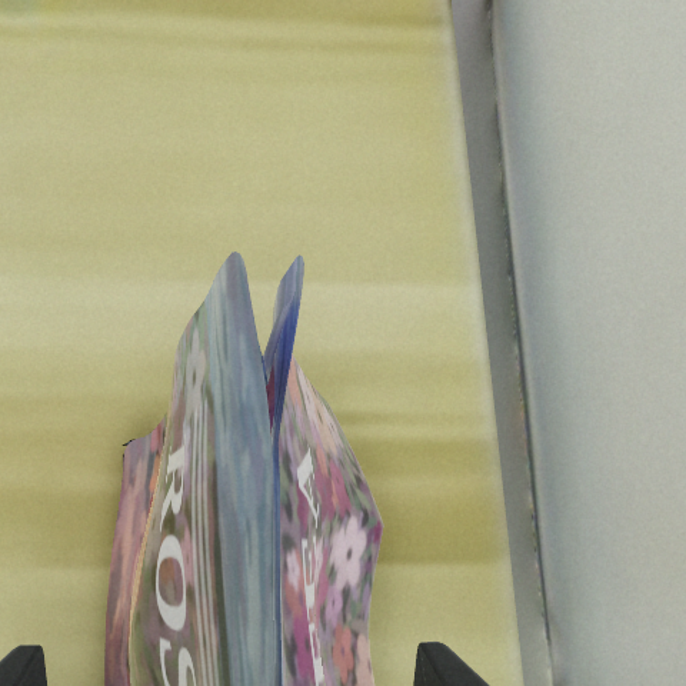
Question: How far do I need to slide sideways to line up with point (458, 393)? Use cm. Number only. Use signs: + is right.
Answer: +7.2

Question: Which way to point (409, 369) from the tool tip, left or right?
Answer: right

Question: Which direction and how far sideways to align the fingertips with point (200, 372)? Use cm. Number only. Positive means right.
Answer: -0.6

Question: From fingertips to the pink patterned tea pouch, what's the distance? Use cm. Number only.
Answer: 3.9

Question: Tell me the along-axis distance from the gripper's tips to point (409, 369). Use cm. Number only.
Answer: 17.6

Question: Teleop check — nudging the hand 40 centimetres forward, would it still be short of point (458, 393)? True or false?
Answer: False

